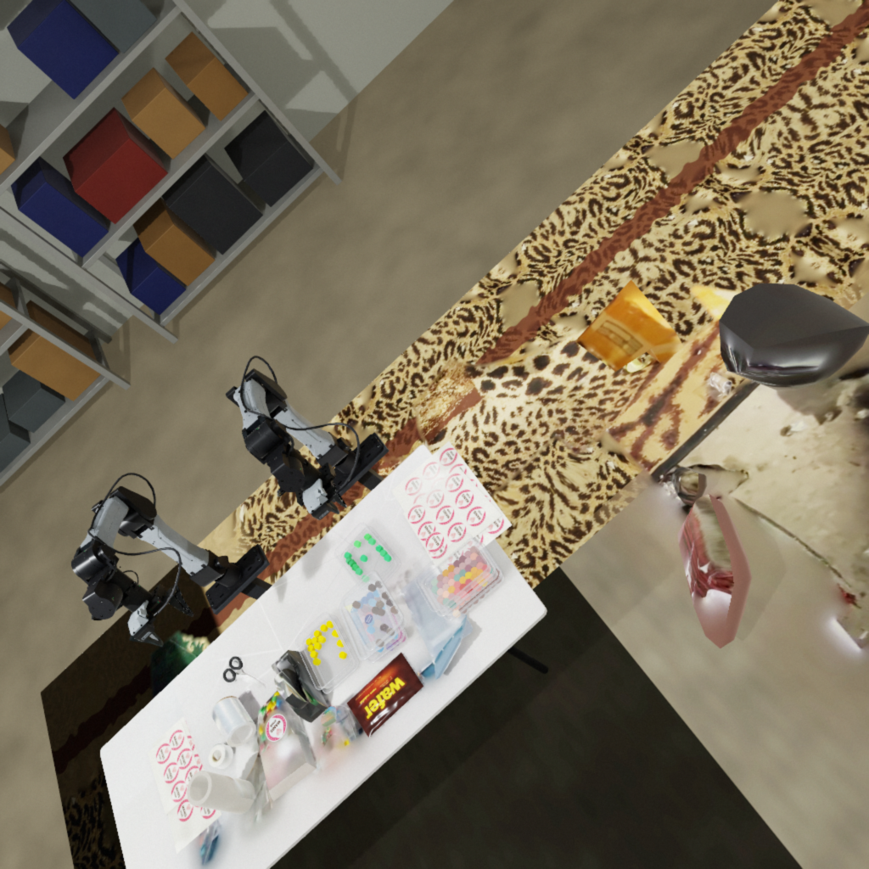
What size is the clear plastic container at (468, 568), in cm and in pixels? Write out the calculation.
Real size ≈ 16.9 cm
Edges: (424, 597), (481, 549)
Size in pixels = sqrt((481 - 424)^2 + (597 - 549)^2) = 75 px
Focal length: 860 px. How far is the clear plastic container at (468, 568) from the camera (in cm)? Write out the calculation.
Distance from the camera = focal length * real size / size in pixels = 860 * 16.9 / 75 = 193.8 cm
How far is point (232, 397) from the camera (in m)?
2.039
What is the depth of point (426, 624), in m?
2.038
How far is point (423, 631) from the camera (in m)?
2.033
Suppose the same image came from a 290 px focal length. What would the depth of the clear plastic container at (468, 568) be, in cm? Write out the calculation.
Distance from the camera = focal length * real size / size in pixels = 290 * 16.9 / 75 = 65.3 cm
